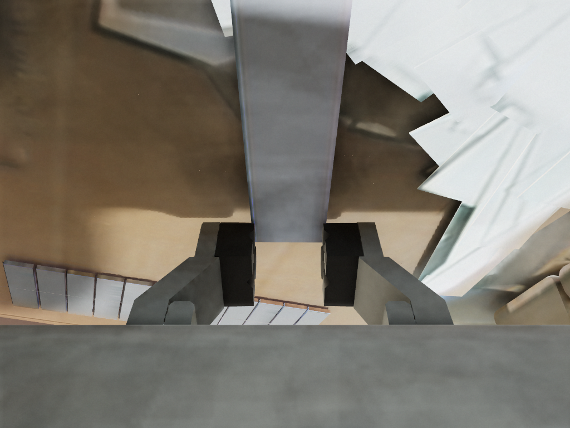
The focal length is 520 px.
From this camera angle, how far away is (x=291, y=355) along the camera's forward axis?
93mm

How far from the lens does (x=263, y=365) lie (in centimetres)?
9.1

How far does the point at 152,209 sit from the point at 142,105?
0.04 m

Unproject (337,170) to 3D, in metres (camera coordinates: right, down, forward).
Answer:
(0.015, -0.012, 0.144)

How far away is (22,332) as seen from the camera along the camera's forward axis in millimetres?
98

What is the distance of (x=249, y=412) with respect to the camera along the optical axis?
84 millimetres

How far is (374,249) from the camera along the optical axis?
5.21 inches

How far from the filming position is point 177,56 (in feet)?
0.37

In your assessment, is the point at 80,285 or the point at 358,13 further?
the point at 80,285

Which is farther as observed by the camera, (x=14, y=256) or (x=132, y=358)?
(x=14, y=256)

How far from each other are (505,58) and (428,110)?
23mm

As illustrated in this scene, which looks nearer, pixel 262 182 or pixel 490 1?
pixel 490 1

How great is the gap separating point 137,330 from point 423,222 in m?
0.10

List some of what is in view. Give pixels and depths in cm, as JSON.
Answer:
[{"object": "grey strip", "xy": [291, 203], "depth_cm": 13.5}]

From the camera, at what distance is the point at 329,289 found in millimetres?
137

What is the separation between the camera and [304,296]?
0.697 feet

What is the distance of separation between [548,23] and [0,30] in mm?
110

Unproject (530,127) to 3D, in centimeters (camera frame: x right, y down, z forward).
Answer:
(5.8, -2.0, 12.2)
